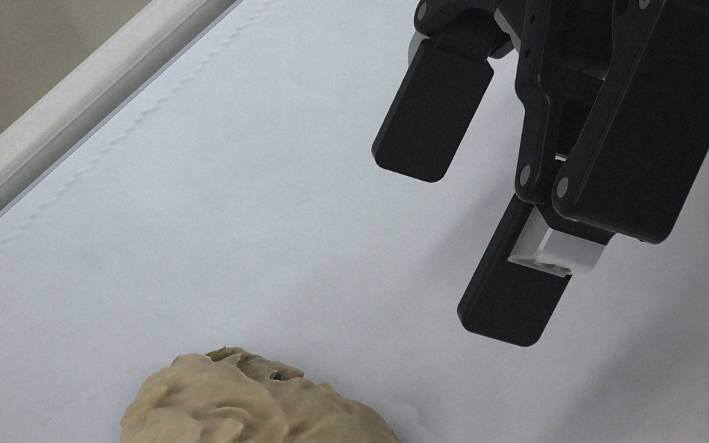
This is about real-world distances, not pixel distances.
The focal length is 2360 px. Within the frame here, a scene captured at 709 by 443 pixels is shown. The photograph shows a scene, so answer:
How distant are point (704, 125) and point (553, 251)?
4.8 cm

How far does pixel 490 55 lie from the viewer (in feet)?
2.146

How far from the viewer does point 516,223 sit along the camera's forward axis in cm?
56.9

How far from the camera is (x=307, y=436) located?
2.128 feet

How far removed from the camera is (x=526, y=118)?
0.569m

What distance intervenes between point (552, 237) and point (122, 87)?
27.9cm

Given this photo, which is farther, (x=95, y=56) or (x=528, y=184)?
(x=95, y=56)

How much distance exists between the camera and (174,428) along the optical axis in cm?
65.3

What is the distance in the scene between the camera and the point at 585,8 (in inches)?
22.19

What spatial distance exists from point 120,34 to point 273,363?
0.595 feet

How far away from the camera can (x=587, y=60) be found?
57.7 cm

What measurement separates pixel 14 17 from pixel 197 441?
45.9 centimetres

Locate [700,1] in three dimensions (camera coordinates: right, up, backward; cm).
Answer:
(7.7, 4.9, -52.9)

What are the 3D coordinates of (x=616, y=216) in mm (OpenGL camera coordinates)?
(60, 1, -541)

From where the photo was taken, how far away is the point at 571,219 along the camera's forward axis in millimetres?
542

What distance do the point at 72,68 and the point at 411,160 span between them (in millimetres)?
425

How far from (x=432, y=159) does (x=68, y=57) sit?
0.425 m

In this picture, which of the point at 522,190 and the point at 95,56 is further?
the point at 95,56

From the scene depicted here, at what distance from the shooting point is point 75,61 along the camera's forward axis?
1053 mm

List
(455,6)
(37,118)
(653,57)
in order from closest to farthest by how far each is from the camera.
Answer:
(653,57)
(455,6)
(37,118)

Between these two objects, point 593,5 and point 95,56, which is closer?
point 593,5

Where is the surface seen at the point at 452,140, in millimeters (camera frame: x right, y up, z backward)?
(27, 23, -660)

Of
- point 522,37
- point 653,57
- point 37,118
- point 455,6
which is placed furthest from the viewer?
point 37,118
